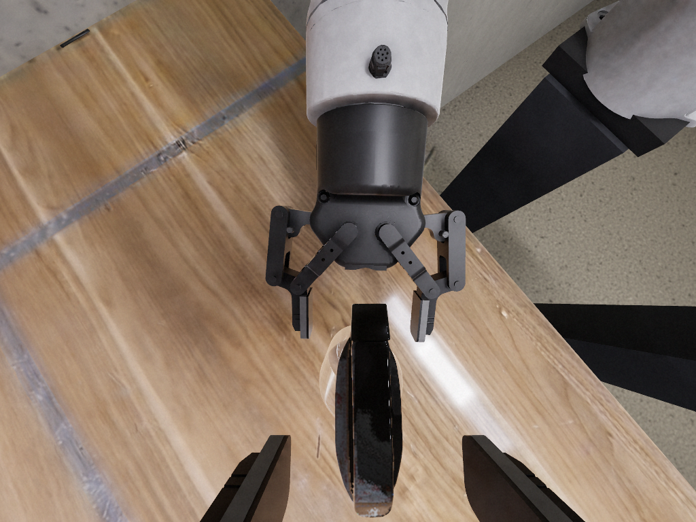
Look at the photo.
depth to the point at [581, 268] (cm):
116.5
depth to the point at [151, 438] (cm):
25.4
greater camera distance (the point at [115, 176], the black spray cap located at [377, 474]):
point at [115, 176]
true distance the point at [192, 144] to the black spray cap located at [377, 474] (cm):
37.5
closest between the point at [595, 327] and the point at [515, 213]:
point at [595, 327]
